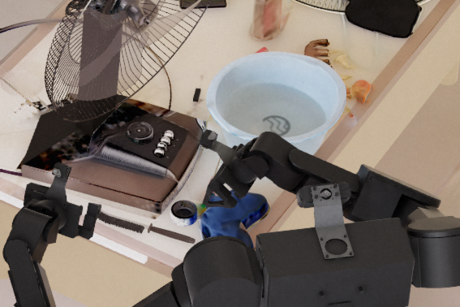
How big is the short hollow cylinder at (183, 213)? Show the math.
Actual size ~ 5.4 cm
Edges: (169, 213), (197, 213)
Apparent size = 197 - 169 = 28 px
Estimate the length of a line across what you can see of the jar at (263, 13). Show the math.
Actual size ~ 6.1 cm
Edges: (253, 13), (281, 15)
Apparent size = sqrt((281 - 253)**2 + (15 - 13)**2) = 28 px
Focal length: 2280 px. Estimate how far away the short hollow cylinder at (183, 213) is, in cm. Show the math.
Depth = focal length * actual size / apparent size = 2280 * 5.4 / 28 = 439.7 cm
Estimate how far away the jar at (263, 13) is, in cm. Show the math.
Depth = focal length * actual size / apparent size = 2280 * 6.1 / 28 = 496.7 cm
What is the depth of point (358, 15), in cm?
503.7
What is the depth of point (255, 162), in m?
4.339
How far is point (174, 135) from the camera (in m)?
4.641
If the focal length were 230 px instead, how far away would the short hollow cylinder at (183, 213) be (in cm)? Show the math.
Depth = focal length * actual size / apparent size = 230 * 5.4 / 28 = 44.4 cm
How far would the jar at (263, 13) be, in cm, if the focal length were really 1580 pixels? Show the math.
Depth = focal length * actual size / apparent size = 1580 * 6.1 / 28 = 344.2 cm
